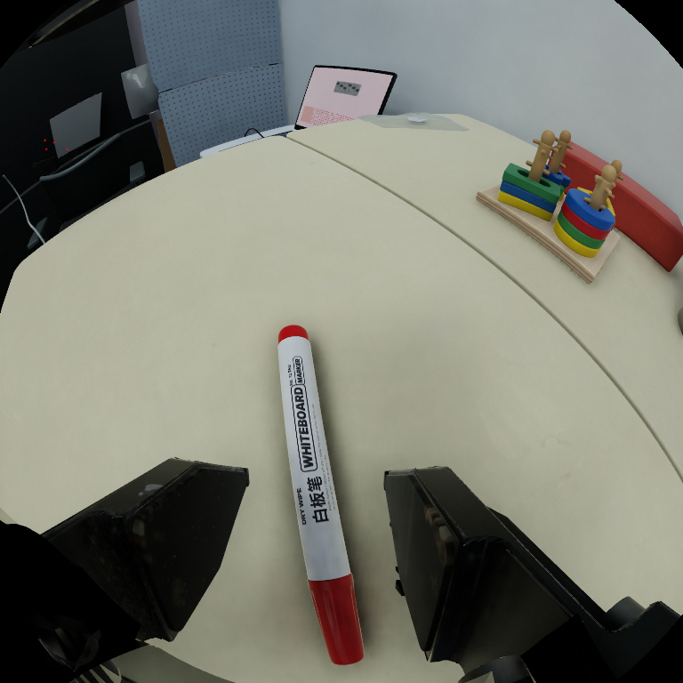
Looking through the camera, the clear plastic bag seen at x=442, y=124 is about 36.6 cm away.
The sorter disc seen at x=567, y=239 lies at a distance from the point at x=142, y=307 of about 30.1 cm.
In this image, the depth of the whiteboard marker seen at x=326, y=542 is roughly 8.2 cm.
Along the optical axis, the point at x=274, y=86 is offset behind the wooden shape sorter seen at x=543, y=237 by 66.1 cm.
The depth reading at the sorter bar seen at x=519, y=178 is 18.4 cm.
